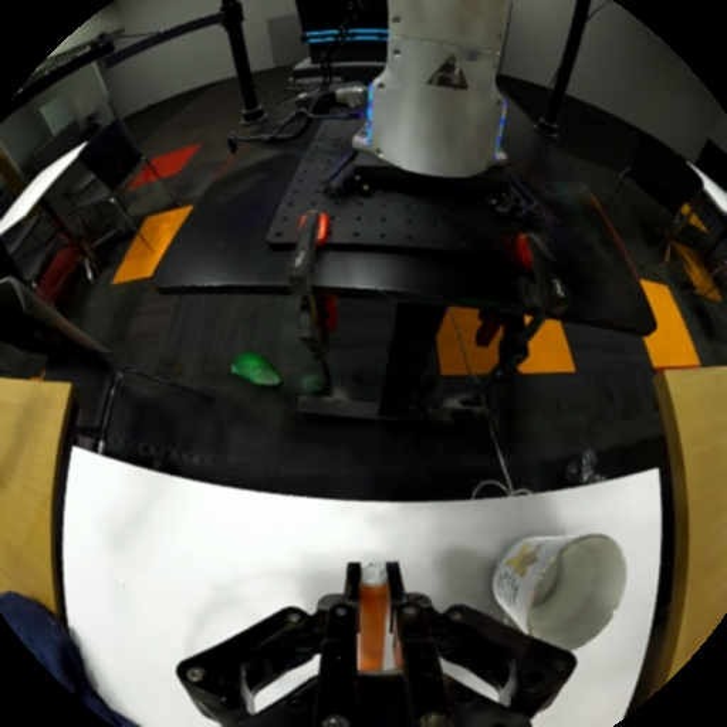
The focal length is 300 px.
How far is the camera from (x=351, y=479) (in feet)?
3.04

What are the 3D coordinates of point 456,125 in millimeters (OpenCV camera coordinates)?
(88, -226, 217)

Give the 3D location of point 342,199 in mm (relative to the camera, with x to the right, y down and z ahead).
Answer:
(-22, -174, 290)

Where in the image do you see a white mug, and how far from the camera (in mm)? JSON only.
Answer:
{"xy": [571, 608], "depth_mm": 154}

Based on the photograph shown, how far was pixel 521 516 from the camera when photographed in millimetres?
234

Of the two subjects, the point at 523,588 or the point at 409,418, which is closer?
the point at 523,588

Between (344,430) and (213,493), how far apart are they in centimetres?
75.6

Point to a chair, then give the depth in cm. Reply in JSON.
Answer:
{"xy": [121, 154], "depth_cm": 96.8}

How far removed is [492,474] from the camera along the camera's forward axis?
91.5cm

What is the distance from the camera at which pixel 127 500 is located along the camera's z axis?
23.9 cm

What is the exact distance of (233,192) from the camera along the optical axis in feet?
1.09

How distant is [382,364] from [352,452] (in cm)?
33.2

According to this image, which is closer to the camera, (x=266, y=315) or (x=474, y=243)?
(x=474, y=243)

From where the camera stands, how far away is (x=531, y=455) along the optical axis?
3.065ft

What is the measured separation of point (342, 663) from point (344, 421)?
954mm

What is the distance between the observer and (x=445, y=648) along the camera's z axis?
0.08m

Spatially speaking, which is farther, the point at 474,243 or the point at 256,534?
the point at 474,243

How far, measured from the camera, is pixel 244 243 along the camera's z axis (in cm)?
28.5

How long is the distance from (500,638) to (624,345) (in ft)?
5.35
